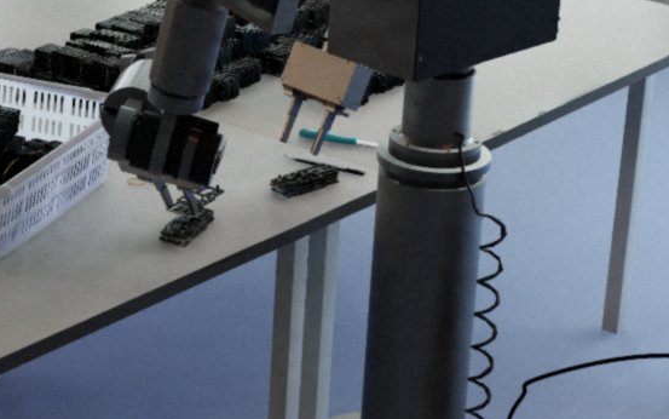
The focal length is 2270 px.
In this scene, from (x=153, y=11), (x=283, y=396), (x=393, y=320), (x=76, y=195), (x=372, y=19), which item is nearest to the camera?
(x=372, y=19)

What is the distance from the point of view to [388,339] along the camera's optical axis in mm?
3346

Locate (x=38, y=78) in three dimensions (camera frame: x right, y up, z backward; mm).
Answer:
(-530, 235, -4061)

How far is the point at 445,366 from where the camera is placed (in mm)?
3354

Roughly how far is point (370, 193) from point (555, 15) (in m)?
0.585

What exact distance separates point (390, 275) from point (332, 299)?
0.749 metres

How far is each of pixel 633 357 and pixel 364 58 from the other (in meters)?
0.554

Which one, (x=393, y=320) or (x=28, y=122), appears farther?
(x=28, y=122)

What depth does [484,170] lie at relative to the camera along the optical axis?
3267 mm

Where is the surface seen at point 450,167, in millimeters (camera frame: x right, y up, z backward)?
(166, 60, -3244)

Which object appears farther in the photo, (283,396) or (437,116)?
(283,396)

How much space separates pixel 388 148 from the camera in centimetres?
329.2

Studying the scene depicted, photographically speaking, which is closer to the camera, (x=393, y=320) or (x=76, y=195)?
(x=393, y=320)

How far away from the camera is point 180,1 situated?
9.586ft

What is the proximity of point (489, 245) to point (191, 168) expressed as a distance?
0.487m

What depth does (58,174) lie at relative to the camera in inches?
137.75

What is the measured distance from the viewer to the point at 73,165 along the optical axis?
3.544 metres

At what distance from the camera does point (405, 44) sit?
3.077 meters

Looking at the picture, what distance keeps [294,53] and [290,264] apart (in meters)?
0.409

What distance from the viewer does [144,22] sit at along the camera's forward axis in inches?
165.92

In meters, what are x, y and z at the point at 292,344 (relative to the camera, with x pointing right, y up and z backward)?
(-0.074, -0.237, -3.987)

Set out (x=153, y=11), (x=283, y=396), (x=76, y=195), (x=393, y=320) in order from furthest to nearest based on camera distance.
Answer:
(x=153, y=11)
(x=283, y=396)
(x=76, y=195)
(x=393, y=320)

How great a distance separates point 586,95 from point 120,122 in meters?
1.468
